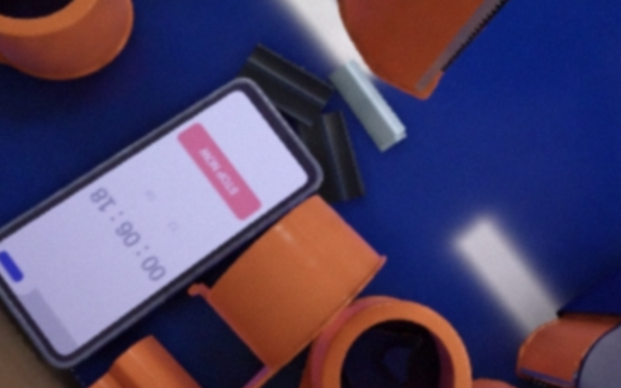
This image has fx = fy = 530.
[request] Which is closer to the camera if you compare the point at (278, 154) and the orange ring holder at (301, 251)?
[reply] the orange ring holder at (301, 251)
[request] Which is closer to the camera if you compare the phone at (138, 205) and the point at (565, 109)?
[reply] the phone at (138, 205)
[request] Which is closer to the camera if you compare the point at (419, 383) and the point at (322, 261)?
[reply] the point at (322, 261)
[request] Can you tell how far the point at (116, 162) is from the camera?
[reply] 301 mm
[request] So how far away from us is the point at (458, 233) in this picture?
[reply] 319 mm
[request] Straight-line distance, the orange ring holder at (301, 251) to the phone at (138, 205)?
[reply] 111 mm
[request] In this photo, does the point at (475, 113) lie less than 450 mm from the point the shot was taken from? (Y/N)
[reply] Y
[request] Not the pixel distance, the real one: how far is the point at (458, 233) from the point at (475, 113)?
[reply] 80 mm
